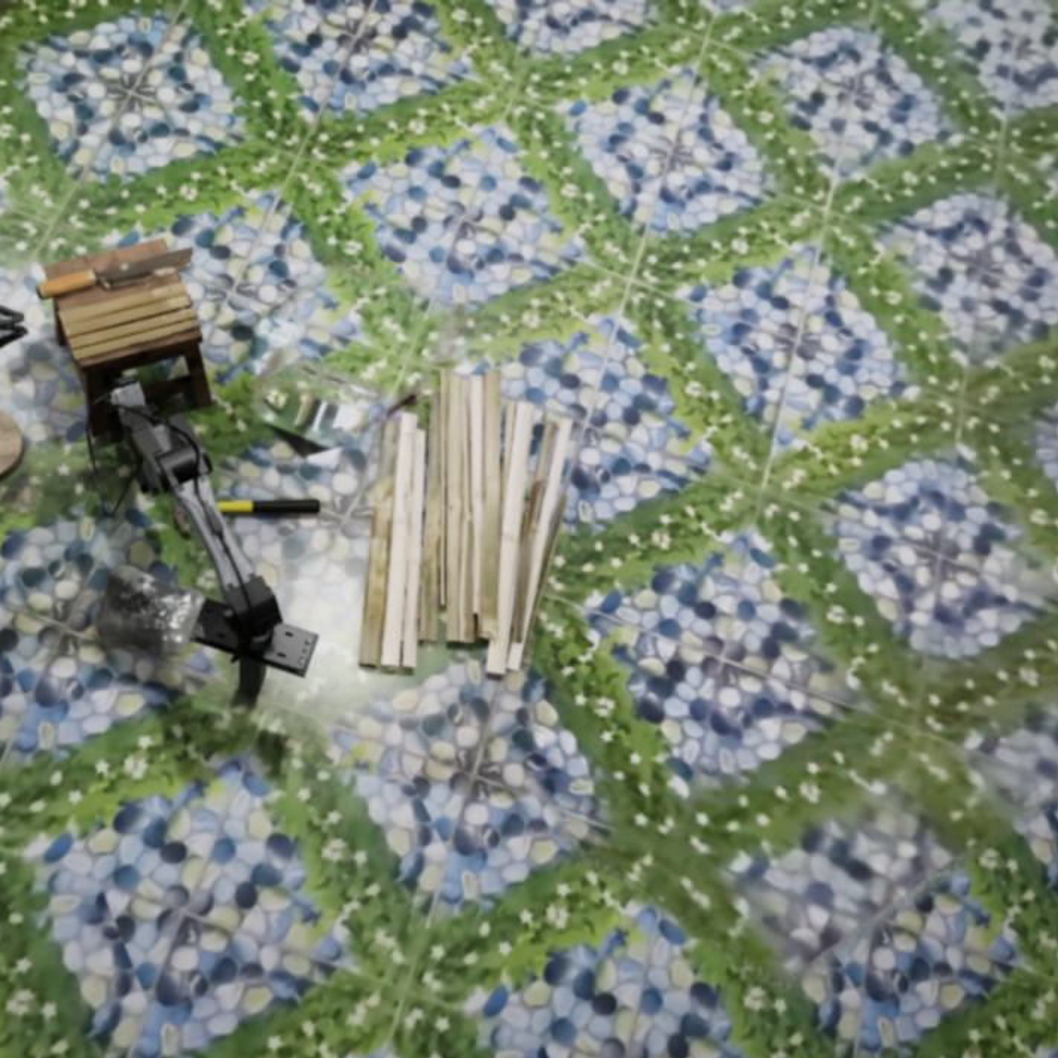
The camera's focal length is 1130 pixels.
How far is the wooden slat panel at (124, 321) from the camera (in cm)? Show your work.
True size ≈ 25.0 cm
Opposite edges: (67, 336), (193, 304)
Size in the image = √((193 − 67)² + (336 − 304)²) = 130 px
Depth = focal length × true size ÷ size in the image = 1130 × 25.0 ÷ 130 = 217.3 cm
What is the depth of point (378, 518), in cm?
239.4
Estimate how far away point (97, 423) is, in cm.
235.1
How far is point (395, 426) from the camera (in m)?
2.473
